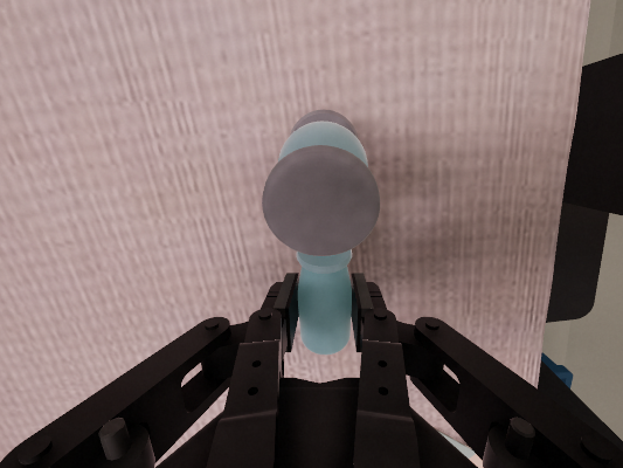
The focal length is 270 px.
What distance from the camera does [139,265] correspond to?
20.0 centimetres

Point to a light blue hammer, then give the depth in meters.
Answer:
(323, 190), 0.072 meters

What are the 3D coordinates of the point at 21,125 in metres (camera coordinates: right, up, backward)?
(-0.172, 0.065, -0.177)

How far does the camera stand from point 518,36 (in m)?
0.14

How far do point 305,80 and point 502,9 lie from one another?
112mm

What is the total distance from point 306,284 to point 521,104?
0.531 ft

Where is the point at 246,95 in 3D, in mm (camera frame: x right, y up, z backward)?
(-37, 81, -162)

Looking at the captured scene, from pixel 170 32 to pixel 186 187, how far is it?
0.09 meters

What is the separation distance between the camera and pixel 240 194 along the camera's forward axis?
18.0cm

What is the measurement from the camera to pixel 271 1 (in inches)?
5.80

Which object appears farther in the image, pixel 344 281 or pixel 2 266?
pixel 2 266

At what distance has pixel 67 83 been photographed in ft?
0.55

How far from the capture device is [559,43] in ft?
0.46

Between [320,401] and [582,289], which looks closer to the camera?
[320,401]

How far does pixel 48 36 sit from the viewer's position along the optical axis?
6.35 inches

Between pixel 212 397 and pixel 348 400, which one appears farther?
pixel 212 397

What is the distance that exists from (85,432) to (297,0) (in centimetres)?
19.2

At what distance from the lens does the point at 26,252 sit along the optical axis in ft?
0.67
